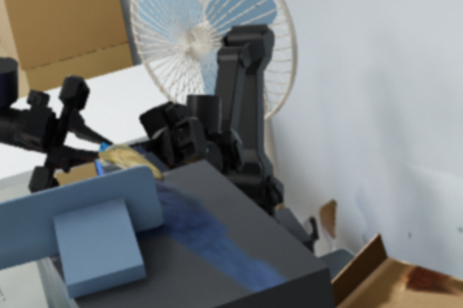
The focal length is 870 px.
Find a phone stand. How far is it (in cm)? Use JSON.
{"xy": [98, 235], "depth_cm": 87.9}
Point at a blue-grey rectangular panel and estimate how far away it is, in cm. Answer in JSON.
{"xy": [14, 246], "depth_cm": 91.1}
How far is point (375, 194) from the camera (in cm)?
187.2
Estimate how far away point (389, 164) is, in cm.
177.8
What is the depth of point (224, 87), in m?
1.49
